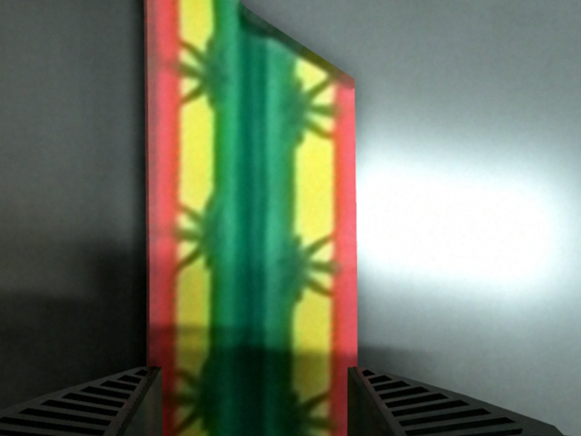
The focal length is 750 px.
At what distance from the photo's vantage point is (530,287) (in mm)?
168

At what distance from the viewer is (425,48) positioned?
166mm

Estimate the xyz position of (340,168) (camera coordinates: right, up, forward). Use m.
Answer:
(0.010, 0.010, 0.158)

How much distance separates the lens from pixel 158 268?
14.6cm

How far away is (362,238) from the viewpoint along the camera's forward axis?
166mm

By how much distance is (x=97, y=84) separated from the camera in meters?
0.16

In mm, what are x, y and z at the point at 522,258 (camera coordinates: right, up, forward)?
(51, -9, 168)

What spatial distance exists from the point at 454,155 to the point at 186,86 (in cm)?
6.0

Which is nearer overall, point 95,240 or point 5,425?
point 5,425

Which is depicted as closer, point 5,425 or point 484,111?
point 5,425

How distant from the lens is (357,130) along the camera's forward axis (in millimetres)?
165

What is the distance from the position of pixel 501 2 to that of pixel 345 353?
0.08 metres

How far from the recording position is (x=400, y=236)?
0.17 m

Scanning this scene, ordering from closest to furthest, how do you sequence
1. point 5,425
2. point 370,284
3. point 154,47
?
point 5,425, point 154,47, point 370,284

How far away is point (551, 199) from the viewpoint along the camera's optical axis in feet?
0.55

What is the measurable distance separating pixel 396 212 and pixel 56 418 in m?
0.09

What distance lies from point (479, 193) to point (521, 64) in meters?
0.03

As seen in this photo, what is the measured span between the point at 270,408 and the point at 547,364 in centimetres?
6.2

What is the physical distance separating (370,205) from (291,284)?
0.03 meters

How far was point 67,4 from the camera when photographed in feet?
0.53

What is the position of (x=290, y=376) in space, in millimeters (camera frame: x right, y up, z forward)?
(0, -34, 159)

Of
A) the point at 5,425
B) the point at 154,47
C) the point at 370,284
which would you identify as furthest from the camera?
the point at 370,284

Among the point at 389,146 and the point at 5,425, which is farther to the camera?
the point at 389,146
